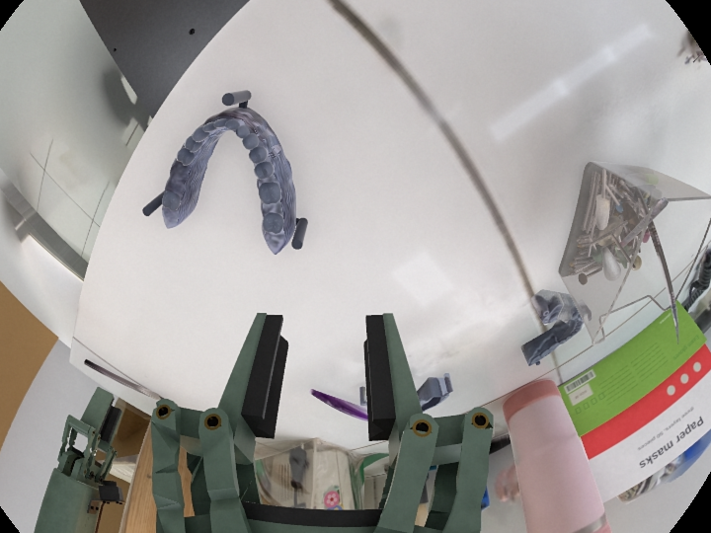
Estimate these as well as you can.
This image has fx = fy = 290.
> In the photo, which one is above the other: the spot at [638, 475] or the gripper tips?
The gripper tips appear above the spot at [638, 475] in the photo.
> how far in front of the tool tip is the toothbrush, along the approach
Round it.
The fingertips would draw level with the toothbrush after a forward move of 4 centimeters.
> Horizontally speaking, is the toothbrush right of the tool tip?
yes
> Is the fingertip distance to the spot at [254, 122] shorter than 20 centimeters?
yes
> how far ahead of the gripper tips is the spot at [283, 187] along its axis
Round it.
The spot at [283, 187] lies ahead of the gripper tips, along the gripper axis, by 3 centimeters.
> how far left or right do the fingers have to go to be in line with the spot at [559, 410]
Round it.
The lateral move that lines the hand up with the spot at [559, 410] is 25 centimeters right.
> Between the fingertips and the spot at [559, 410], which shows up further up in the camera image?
The fingertips are further up in the camera image.
